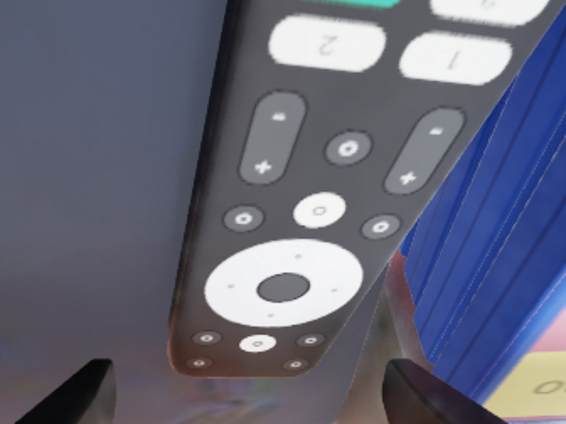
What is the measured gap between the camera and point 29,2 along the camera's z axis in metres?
0.065

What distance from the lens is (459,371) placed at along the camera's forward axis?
117 millimetres

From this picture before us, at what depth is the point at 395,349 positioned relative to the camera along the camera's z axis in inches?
5.87

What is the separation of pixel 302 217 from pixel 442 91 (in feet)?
0.091

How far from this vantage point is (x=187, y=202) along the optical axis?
9.9cm

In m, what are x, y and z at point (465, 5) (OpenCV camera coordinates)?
(0.019, -0.023, 0.060)

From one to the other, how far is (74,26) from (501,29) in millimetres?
54

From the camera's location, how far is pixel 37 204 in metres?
0.093

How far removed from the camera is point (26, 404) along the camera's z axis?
0.160 m

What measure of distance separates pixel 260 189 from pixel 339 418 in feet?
0.474

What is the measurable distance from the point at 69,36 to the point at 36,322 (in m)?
0.082

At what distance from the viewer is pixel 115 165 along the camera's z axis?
0.089m

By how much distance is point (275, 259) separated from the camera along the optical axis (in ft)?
0.298

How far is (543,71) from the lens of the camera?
0.261 feet

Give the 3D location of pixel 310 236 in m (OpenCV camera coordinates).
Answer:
(0.004, 0.004, 0.087)

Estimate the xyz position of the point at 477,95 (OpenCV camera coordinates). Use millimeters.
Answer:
(24, -15, 70)
